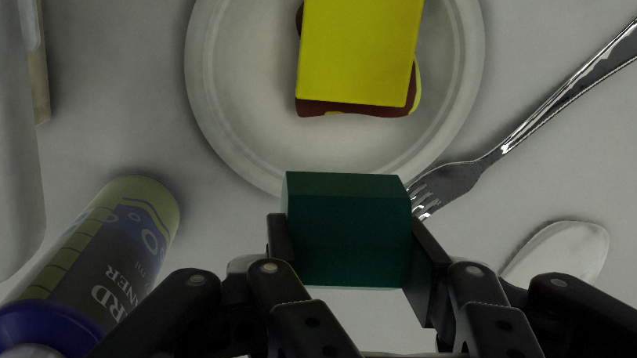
hey which is further back, the green block at column 325, row 221 or the toy cheese at column 362, row 62
Answer in JSON.

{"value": "toy cheese"}

What is the distance between the camera and the point at column 421, row 197? Give it in cm. Answer in JSON.

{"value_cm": 29.8}

Tell me the distance from the viewpoint to the point at column 520, row 157. Give it in cm. Answer in JSON.

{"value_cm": 29.5}

How far away from the viewer does the point at column 230, row 320 sit? Give it in cm. Answer in JSON.

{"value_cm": 11.6}

